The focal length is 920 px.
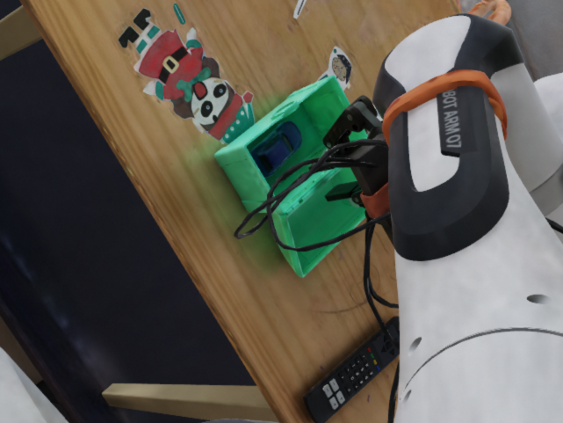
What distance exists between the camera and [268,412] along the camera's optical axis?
103.5cm

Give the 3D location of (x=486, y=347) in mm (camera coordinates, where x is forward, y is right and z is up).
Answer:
(368, 82, -54)

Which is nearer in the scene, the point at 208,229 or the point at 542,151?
the point at 542,151

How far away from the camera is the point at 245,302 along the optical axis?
90.9cm

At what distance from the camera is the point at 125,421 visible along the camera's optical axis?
4.527 ft

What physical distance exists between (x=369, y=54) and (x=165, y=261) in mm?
554

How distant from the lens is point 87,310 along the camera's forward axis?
1.358 metres

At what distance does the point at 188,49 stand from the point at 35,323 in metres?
0.581

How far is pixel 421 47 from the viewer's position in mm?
574

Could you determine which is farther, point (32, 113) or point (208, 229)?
point (32, 113)

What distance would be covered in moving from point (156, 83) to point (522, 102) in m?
0.404

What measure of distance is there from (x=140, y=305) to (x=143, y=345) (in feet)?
0.197

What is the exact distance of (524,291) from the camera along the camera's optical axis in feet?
1.294

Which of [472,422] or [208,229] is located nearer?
[472,422]

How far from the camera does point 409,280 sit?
0.432 meters

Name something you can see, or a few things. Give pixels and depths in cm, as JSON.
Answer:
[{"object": "blue car", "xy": [271, 156], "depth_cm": 91.0}, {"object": "black remote control", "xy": [359, 363], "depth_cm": 96.8}]

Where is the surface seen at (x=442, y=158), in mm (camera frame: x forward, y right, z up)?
(462, 81, 26)

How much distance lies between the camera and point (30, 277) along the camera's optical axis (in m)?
1.311
